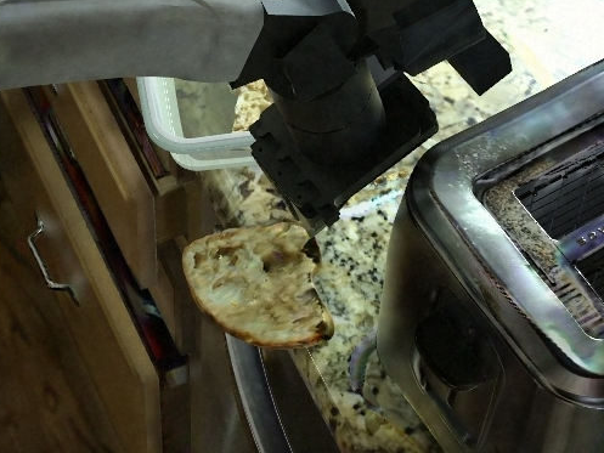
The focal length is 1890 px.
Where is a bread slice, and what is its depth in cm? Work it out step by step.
Pixel: (280, 256)
Edge pixels: (195, 301), (312, 278)
Size in pixels = sqrt((312 - 195)**2 + (301 - 278)**2) = 119 px
Actual size ~ 7.7 cm
Distance from the camera = focal length * actual size / size in pixels = 1890 * 7.7 / 119 = 122.3 cm
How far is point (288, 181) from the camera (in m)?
1.131
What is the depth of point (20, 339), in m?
2.234
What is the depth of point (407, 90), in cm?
113.5
